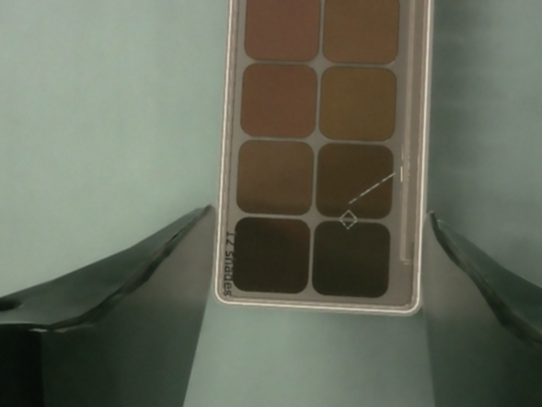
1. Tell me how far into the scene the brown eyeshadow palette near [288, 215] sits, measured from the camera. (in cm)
14.6cm
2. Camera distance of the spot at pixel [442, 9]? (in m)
0.177m
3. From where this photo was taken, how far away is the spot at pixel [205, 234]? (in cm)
13.8cm
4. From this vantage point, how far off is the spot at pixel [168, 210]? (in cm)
17.9cm
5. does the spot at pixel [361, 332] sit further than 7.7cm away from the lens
yep
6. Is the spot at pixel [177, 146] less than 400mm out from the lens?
yep
